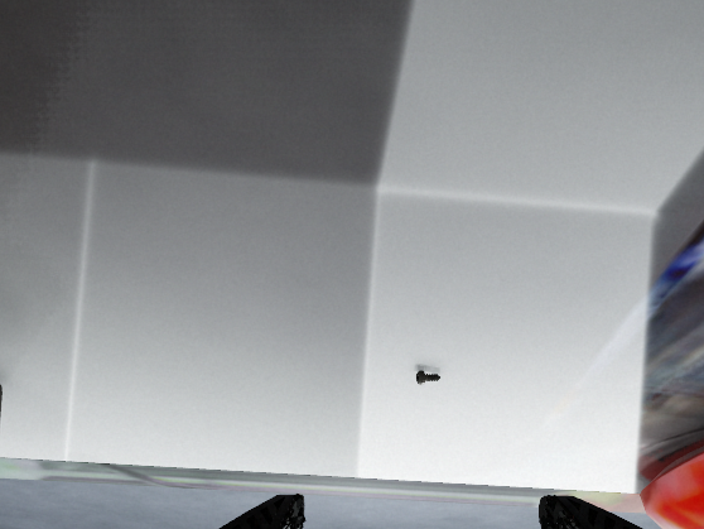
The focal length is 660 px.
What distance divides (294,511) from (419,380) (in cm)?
15.1

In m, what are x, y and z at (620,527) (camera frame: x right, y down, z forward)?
(0.040, 0.039, 0.098)

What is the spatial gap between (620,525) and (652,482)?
265 millimetres

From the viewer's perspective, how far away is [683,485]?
0.305 m

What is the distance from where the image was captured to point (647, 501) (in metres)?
0.336

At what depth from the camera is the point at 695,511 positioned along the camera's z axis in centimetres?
30.0

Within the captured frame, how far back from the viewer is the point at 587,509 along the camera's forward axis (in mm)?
102

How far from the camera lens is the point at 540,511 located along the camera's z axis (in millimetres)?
113

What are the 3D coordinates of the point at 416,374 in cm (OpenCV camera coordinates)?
(2.5, 4.2, 25.3)

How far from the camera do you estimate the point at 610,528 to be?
10.1 cm

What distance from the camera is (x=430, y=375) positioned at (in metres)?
0.252

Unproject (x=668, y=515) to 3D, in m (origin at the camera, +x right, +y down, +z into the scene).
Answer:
(0.154, 0.122, 0.319)

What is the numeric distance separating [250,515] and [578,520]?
0.050 metres

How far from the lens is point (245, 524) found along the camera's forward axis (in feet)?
0.324

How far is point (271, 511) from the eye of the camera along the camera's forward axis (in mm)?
102

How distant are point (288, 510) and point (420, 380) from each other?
15.1 centimetres
